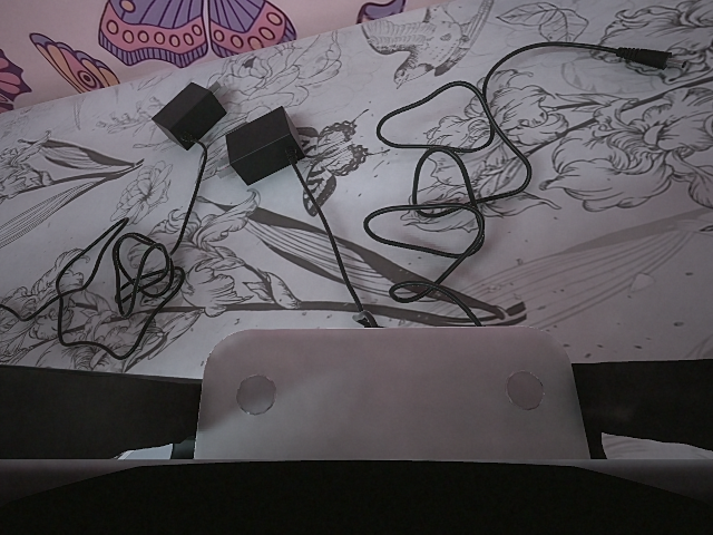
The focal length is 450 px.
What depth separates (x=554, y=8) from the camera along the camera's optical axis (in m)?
0.315

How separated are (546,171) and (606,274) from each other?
7.0 cm

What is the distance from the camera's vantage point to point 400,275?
0.246 metres

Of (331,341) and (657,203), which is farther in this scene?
(657,203)

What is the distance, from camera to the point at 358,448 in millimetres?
75

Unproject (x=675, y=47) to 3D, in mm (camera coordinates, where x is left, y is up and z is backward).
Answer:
(-185, 128, -262)

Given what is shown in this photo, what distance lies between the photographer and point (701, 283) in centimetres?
19.3

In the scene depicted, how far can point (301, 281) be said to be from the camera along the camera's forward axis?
0.879 feet

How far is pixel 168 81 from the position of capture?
457 millimetres

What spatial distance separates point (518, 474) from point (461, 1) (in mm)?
411

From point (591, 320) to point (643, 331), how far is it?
0.066 feet

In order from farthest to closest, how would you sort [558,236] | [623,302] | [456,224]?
[456,224] > [558,236] > [623,302]

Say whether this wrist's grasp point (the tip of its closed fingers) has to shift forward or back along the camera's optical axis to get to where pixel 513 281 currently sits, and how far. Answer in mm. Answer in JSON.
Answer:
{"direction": "forward", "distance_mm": 125}

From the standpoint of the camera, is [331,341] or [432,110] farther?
[432,110]

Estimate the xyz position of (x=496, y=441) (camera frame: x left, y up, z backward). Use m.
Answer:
(-0.024, -0.029, -0.076)

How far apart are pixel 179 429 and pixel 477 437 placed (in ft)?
0.159

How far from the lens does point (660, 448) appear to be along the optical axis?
6.65 inches

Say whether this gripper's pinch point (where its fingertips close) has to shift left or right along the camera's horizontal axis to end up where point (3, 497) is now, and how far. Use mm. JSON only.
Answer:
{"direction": "left", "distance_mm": 16}

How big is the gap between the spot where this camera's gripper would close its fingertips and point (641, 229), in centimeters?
18.1

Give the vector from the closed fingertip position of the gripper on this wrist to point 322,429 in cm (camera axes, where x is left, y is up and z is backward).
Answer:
(1.2, 0.4, 2.1)

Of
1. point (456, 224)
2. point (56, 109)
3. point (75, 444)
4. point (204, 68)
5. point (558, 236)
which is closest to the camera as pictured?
point (75, 444)

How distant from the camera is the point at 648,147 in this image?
0.235 metres

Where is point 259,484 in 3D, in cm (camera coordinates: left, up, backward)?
(0.4, -0.8, -1.7)

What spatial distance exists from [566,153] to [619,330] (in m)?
0.106

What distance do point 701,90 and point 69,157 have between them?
51.1 cm

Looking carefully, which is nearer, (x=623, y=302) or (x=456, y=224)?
(x=623, y=302)

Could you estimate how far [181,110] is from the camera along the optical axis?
1.212 ft
